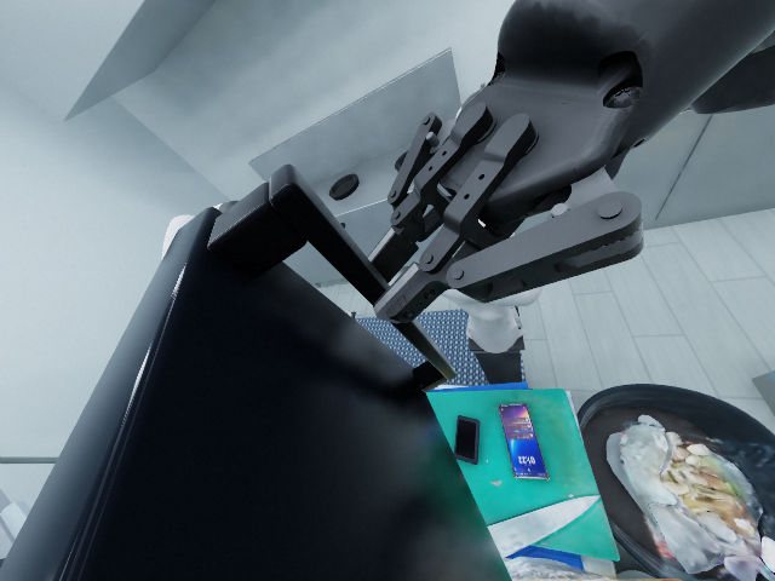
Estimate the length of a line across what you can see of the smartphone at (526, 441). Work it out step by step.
Actual size ~ 7.8 cm
Edge pixels: (507, 447), (537, 438)
Size in pixels = sqrt((537 - 507)**2 + (447 - 438)**2) = 31 px
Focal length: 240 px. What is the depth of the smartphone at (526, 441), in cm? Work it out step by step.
Distance from the camera = focal length * actual size / size in pixels = 240 * 7.8 / 31 = 60.4 cm
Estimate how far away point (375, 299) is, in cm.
13.1
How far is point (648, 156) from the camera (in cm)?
120.1
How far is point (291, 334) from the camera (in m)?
0.10
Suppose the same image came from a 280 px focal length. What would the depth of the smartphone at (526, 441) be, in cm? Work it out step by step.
Distance from the camera = focal length * actual size / size in pixels = 280 * 7.8 / 31 = 70.5 cm
